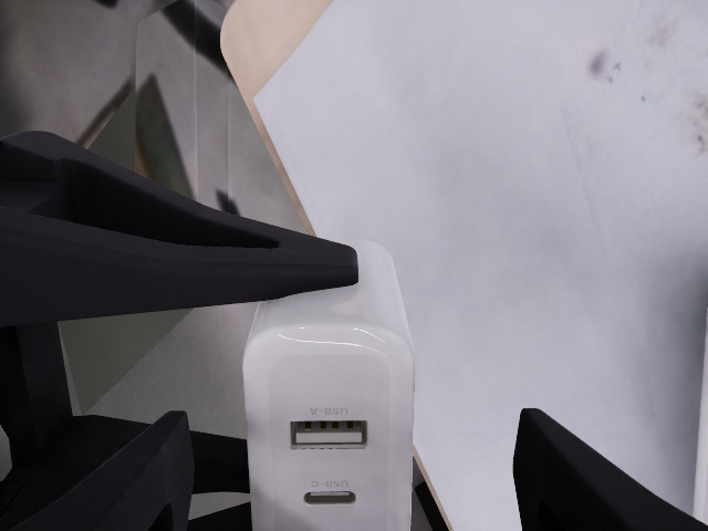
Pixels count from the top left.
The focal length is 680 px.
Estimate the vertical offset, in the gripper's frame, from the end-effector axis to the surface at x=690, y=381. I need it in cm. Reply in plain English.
Shift 5.7 centimeters down.

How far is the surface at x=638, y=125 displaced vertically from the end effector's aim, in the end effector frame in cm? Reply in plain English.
About 1.0 centimeters up.

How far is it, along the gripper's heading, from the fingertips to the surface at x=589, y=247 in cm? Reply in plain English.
That'd be 13.1 centimeters.

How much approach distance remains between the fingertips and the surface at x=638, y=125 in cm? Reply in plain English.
The surface at x=638, y=125 is 14.5 centimeters ahead.

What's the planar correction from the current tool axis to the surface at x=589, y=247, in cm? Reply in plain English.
It's 8.7 centimeters right and 3.1 centimeters down.

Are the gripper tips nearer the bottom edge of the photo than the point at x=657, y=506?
No.

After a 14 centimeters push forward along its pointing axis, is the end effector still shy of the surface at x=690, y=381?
No

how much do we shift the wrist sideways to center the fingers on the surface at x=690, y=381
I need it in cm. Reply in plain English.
11.0 centimeters right or so.

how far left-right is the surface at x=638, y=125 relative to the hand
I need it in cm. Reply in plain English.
Probably 10.2 centimeters right.

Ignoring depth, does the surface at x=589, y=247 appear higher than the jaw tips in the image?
Yes.

